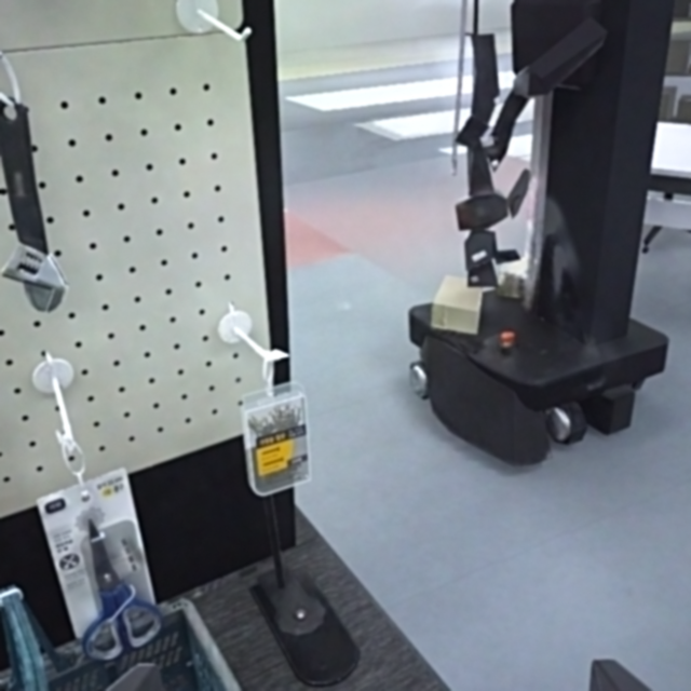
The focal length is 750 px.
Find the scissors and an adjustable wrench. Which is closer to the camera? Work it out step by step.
Scissors: at (123, 590), depth ≈ 68.0 cm
Adjustable wrench: at (16, 139), depth ≈ 49.1 cm
Compare the depths: 49.1 < 68.0
Closer: adjustable wrench
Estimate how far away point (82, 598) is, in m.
0.672
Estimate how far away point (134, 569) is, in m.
0.686
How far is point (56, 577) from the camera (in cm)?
83.9
